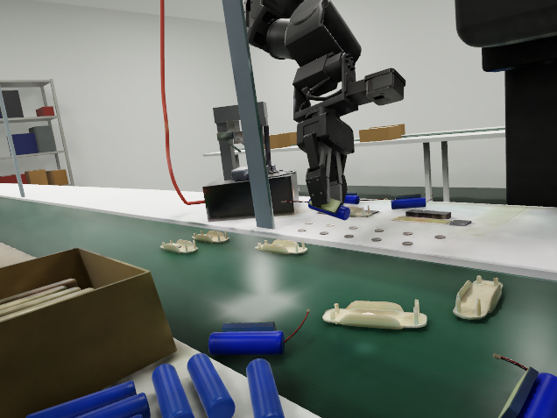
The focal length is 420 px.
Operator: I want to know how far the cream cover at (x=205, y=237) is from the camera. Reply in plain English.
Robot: 79.1 centimetres.
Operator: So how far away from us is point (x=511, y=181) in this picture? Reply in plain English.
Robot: Around 80.1 centimetres.
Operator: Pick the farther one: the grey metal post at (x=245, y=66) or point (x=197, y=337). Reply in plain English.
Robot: It would be the grey metal post at (x=245, y=66).
